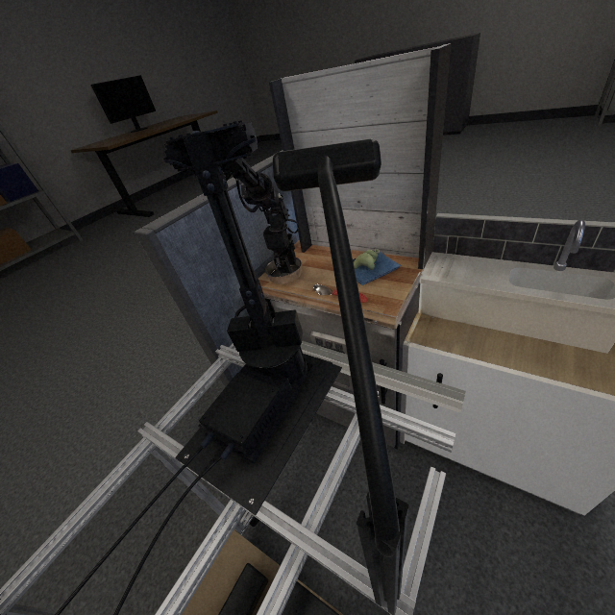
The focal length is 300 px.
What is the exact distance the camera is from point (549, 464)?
718 mm

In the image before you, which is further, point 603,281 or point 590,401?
point 603,281

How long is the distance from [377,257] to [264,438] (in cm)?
50.3

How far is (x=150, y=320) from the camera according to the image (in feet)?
5.986

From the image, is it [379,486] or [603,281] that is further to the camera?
[603,281]

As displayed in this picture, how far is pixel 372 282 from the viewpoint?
72.3 cm

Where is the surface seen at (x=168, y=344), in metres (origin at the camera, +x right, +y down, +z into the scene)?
(-0.743, 0.198, 1.623)

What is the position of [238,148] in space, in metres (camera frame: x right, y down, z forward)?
(-0.077, -0.179, 0.341)

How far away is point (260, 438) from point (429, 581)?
68.3cm

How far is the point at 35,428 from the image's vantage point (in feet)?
4.418

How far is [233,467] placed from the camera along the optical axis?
1.436ft

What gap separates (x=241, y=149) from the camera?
0.351 m

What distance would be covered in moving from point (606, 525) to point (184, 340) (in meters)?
1.700

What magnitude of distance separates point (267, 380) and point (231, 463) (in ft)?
0.422

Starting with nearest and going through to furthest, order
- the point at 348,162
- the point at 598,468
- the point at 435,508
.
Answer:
the point at 348,162 → the point at 435,508 → the point at 598,468

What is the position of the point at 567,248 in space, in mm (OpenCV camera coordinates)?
(521, -119, 608)

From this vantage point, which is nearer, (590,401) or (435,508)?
(435,508)

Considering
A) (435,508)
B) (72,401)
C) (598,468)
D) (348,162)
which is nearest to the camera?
(348,162)

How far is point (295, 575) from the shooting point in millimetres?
355

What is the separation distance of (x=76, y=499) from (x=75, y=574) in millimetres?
242

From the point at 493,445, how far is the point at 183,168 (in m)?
0.913

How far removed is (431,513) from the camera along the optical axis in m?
0.374

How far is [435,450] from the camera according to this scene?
3.063 feet
